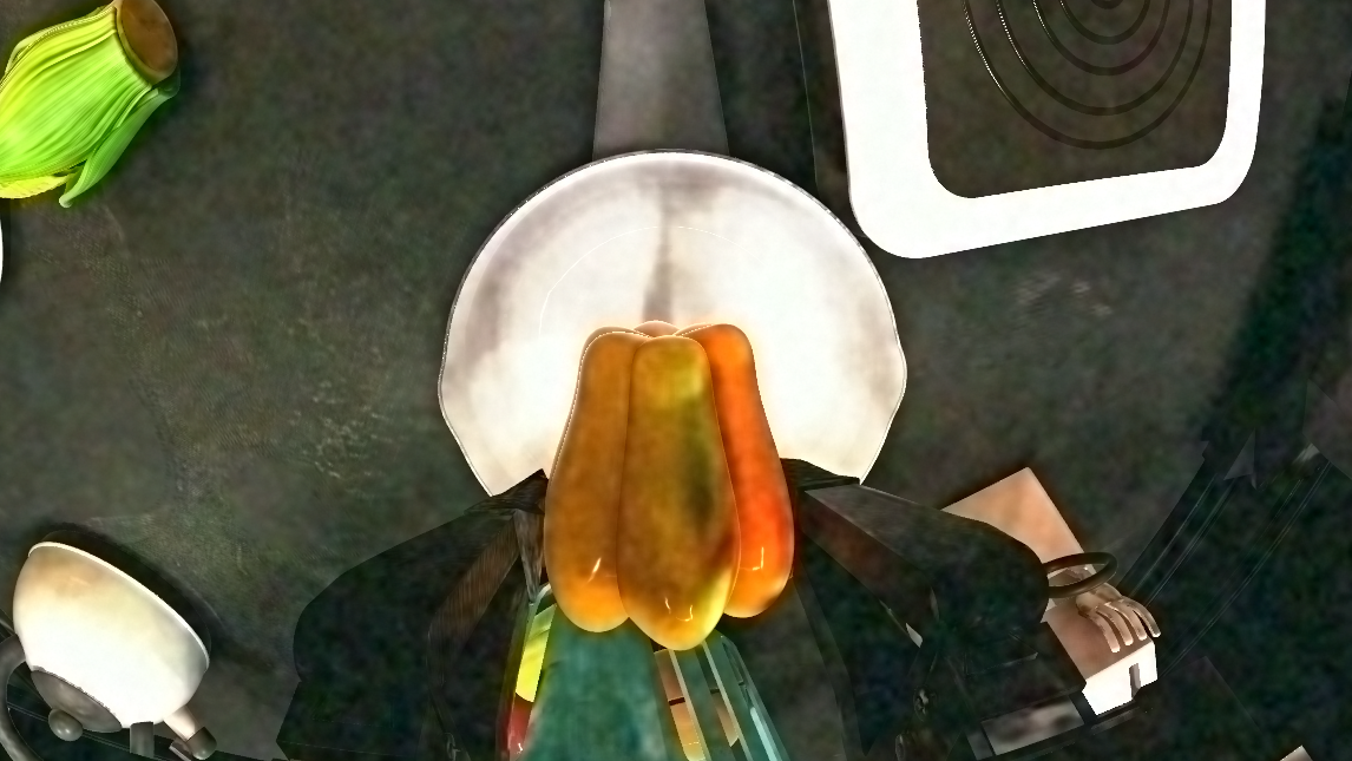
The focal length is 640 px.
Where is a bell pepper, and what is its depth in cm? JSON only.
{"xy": [655, 545], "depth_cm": 10.0}
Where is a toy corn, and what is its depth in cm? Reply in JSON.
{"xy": [90, 86], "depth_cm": 10.1}
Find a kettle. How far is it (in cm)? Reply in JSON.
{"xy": [123, 622], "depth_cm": 22.0}
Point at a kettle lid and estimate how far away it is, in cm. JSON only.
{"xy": [70, 709], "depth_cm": 19.5}
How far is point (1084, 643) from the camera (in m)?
0.161
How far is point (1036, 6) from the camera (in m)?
0.107
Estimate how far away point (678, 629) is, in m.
0.100
